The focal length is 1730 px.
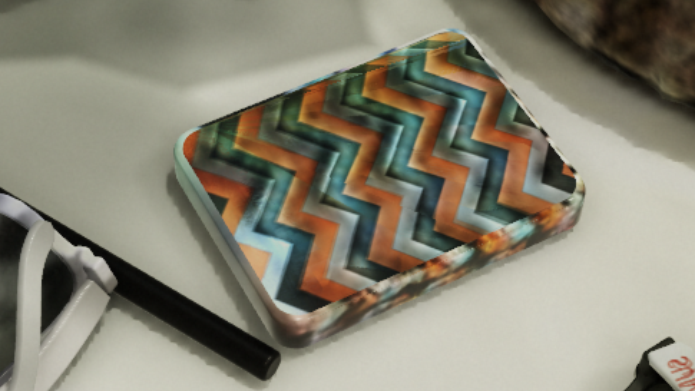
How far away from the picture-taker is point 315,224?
51.3 cm

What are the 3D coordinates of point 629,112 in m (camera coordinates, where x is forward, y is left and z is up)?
(0.560, -0.091, 0.027)

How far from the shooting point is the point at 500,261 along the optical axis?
52.4 cm

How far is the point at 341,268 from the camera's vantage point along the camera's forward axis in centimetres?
50.3

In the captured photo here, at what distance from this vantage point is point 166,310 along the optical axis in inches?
19.77

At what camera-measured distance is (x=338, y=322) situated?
50.1 centimetres

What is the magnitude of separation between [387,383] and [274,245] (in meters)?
0.052

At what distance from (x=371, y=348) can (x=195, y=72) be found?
12.1 cm

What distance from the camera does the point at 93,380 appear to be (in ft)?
1.634

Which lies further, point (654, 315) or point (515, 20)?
point (515, 20)

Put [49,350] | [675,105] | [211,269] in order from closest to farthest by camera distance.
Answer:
[49,350], [211,269], [675,105]

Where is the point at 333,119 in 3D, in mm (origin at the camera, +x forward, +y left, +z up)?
(537, 4, 24)

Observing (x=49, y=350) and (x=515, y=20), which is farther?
(x=515, y=20)

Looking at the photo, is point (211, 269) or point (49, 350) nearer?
point (49, 350)

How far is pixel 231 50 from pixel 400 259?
4.37 inches

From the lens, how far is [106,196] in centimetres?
53.8

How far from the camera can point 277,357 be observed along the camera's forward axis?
1.618 feet

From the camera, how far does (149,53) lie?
0.574 metres

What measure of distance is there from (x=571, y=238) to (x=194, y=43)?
0.144m

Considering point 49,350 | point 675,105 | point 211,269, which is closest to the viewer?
point 49,350

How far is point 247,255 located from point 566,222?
0.098 m

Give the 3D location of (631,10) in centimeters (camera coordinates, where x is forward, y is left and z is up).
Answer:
(52.8, -8.6, 5.6)
